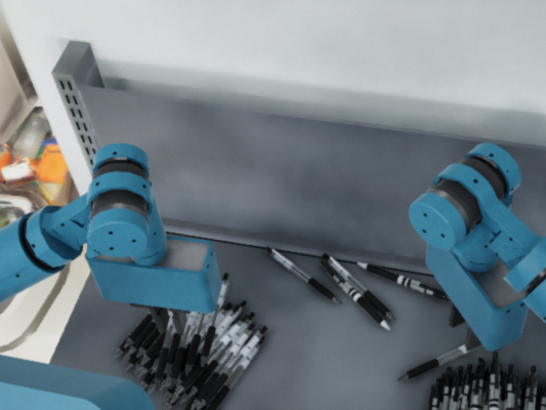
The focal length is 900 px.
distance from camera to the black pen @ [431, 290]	118.9 centimetres
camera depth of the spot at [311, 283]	121.5 centimetres
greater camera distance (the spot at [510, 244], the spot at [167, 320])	the spot at [167, 320]
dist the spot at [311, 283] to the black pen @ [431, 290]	16.0 centimetres
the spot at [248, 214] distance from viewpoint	125.9 centimetres
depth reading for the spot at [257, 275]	124.2 centimetres
